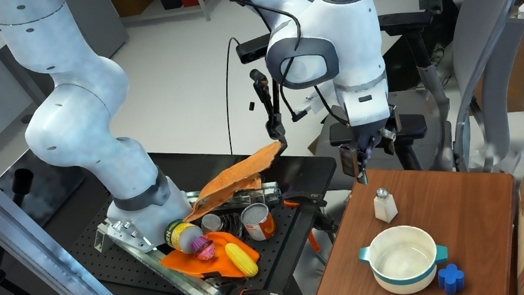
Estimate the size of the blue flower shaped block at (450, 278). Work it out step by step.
True size: about 4.8 cm
Opposite edges: (444, 268), (457, 290)
Apparent size = sqrt((457 - 444)^2 + (290 - 268)^2) = 26 px
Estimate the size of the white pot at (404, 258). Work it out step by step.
True size: about 13.1 cm
Opposite edges: (383, 230), (428, 284)
Apparent size = sqrt((428 - 383)^2 + (284 - 230)^2) = 70 px
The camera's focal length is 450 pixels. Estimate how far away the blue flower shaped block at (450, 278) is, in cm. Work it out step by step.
Depth = focal length * true size / apparent size = 450 * 4.8 / 26 = 83.1 cm
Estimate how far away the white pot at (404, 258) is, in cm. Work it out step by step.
Depth = focal length * true size / apparent size = 450 * 13.1 / 70 = 84.2 cm
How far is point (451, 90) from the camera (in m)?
2.428
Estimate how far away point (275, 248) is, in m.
0.997
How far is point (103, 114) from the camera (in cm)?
82.9
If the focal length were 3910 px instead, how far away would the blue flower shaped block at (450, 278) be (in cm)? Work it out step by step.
Depth = focal length * true size / apparent size = 3910 * 4.8 / 26 = 721.8 cm
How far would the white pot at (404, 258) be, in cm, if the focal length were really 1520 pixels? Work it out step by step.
Depth = focal length * true size / apparent size = 1520 * 13.1 / 70 = 284.5 cm
